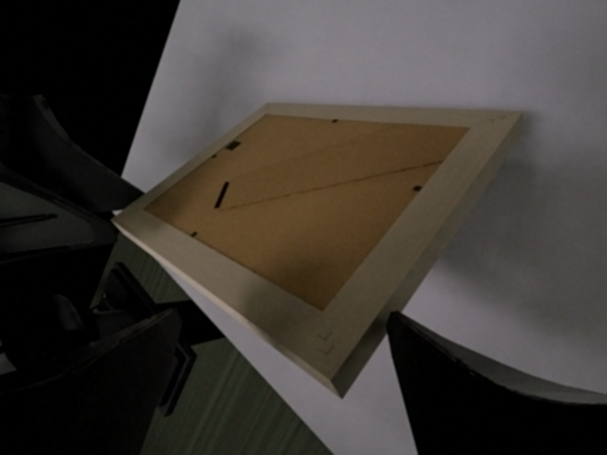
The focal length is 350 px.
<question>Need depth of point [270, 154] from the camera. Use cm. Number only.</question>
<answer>28.2</answer>
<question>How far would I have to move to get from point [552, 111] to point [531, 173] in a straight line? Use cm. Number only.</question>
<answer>4.3</answer>
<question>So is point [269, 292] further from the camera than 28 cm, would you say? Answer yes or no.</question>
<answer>no</answer>
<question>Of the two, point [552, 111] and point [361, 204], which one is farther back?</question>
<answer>point [552, 111]</answer>
